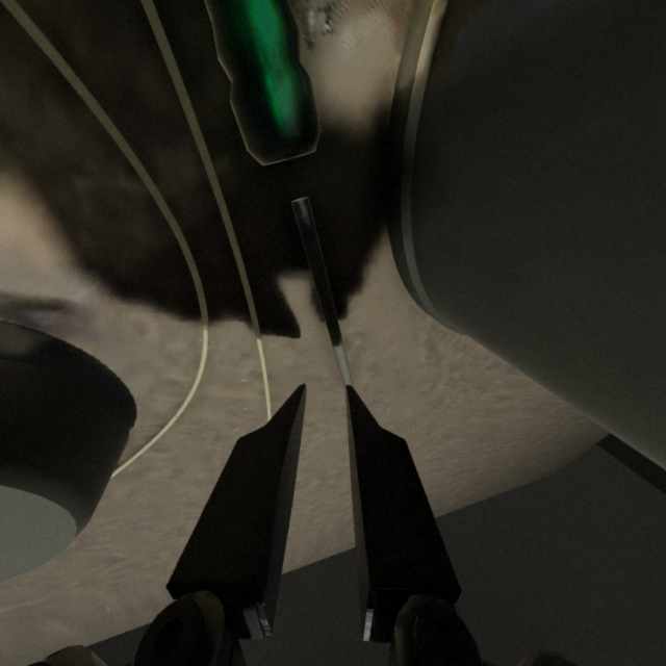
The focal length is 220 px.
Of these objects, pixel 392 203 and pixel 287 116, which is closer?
pixel 287 116

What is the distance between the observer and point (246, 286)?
0.296 ft

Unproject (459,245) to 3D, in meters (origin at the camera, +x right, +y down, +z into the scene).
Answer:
(0.039, -0.027, 0.067)

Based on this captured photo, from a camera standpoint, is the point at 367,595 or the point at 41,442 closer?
the point at 367,595

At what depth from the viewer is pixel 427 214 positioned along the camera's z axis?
0.075 meters

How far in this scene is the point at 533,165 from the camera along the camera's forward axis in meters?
0.043

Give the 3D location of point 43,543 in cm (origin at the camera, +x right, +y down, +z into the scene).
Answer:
(-9.9, 7.2, 7.4)

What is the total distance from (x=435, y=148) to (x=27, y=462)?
0.487 ft

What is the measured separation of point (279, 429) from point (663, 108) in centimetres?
8.6

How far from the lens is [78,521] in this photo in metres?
0.074

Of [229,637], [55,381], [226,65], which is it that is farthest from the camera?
[55,381]

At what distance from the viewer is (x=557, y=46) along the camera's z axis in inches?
1.45

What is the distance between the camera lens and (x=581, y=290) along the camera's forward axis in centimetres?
4.3

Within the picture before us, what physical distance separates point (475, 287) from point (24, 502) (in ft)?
0.487

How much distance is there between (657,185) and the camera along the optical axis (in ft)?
0.101

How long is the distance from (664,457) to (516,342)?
0.121ft

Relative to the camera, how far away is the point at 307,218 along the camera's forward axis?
74 millimetres

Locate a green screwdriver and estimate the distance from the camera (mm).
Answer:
(259, 60), 48 mm
